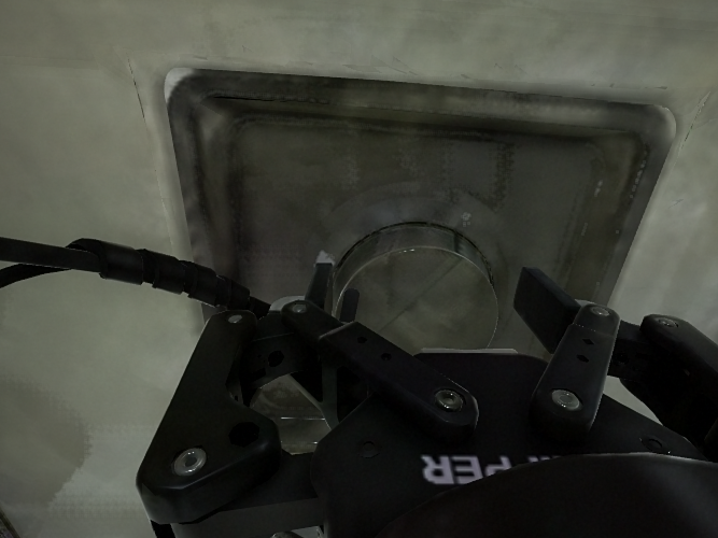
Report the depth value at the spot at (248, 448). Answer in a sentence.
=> From where the picture was taken, the spot at (248, 448) is about 6.6cm away.
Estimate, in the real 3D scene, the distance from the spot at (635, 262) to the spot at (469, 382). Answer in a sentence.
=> The direct distance between the spot at (635, 262) and the spot at (469, 382) works out to 15.3cm.
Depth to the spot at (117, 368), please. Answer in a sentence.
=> The camera is separated from the spot at (117, 368) by 20.6cm.
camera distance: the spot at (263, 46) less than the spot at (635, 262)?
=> yes
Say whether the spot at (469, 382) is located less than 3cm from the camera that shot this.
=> no
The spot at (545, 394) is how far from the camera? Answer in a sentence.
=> Seen from the camera, the spot at (545, 394) lies at a depth of 7.3cm.
